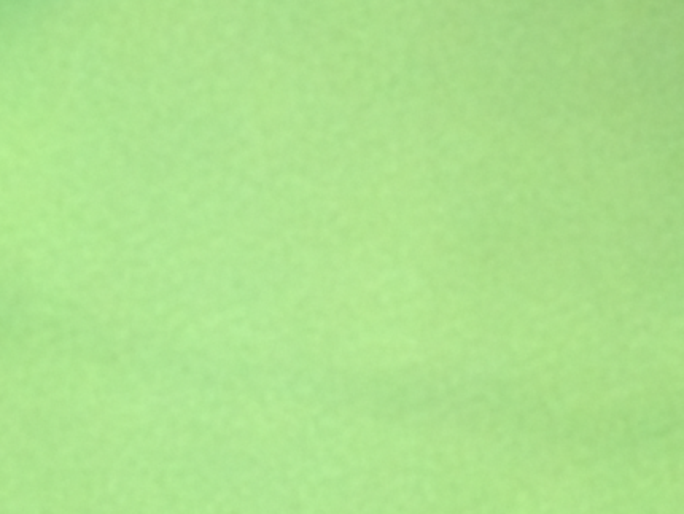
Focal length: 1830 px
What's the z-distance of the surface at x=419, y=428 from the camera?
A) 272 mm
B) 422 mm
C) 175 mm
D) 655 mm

A

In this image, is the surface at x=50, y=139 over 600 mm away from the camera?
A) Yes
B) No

B

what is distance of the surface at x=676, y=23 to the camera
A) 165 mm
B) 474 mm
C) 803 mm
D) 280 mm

D

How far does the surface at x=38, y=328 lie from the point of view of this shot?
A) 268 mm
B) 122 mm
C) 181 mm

A

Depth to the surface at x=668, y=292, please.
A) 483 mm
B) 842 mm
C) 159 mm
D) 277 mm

D

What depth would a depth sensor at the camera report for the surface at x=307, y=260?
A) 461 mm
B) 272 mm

B

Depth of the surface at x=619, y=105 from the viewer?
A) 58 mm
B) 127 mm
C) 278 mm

C

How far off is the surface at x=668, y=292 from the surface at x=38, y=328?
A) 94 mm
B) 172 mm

A

